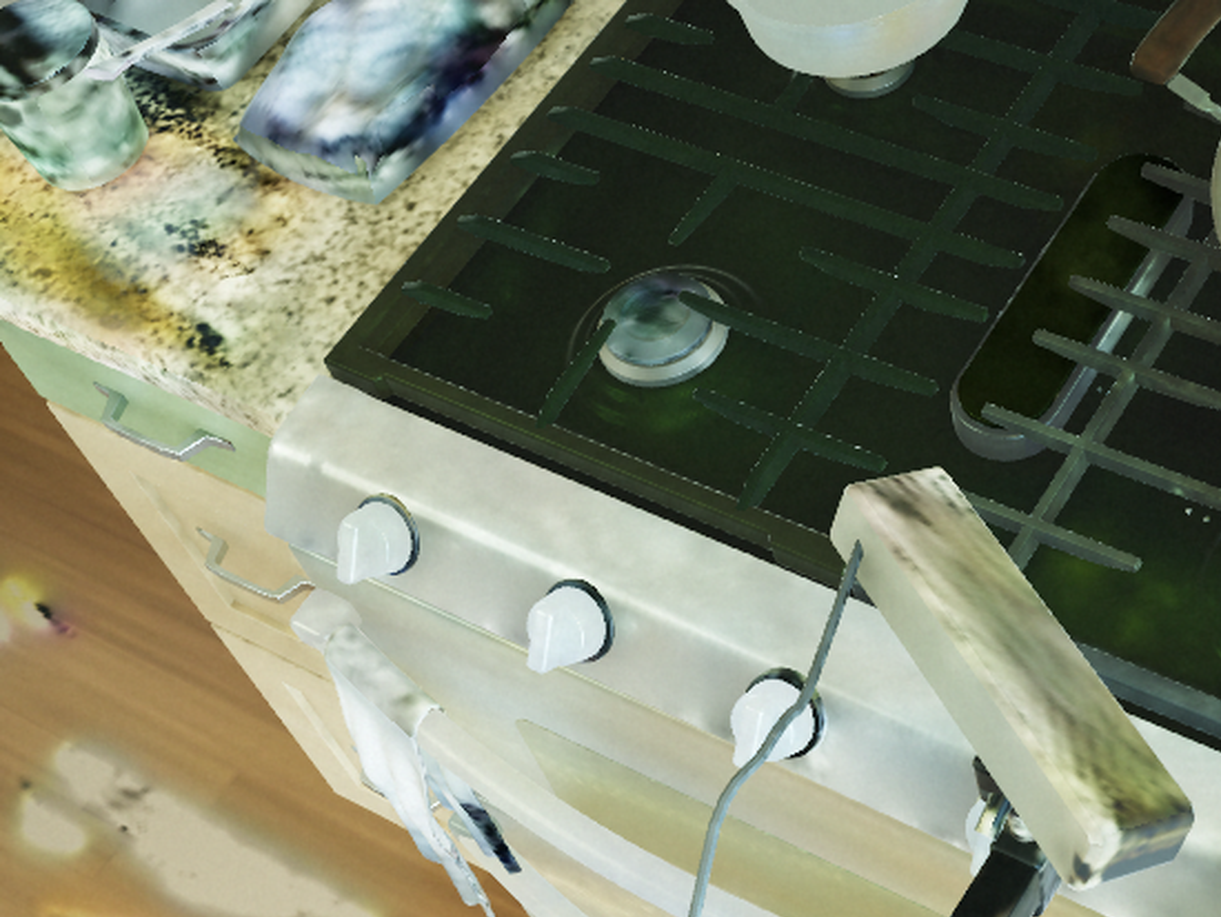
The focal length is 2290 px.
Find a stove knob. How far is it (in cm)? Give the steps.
Pixel: (382, 549)
Opposite edges: (374, 501), (374, 576)
Apparent size = 576 - 501 = 75 px
Actual size ≈ 4.3 cm
Distance = focal length * actual size / apparent size = 2290 * 4.3 / 75 = 131.3 cm
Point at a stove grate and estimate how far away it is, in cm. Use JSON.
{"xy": [584, 94], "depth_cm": 148.3}
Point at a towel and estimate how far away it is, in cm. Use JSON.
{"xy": [394, 756], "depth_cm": 140.3}
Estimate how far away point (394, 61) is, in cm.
153.2
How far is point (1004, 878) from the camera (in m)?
0.847
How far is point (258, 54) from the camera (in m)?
1.593
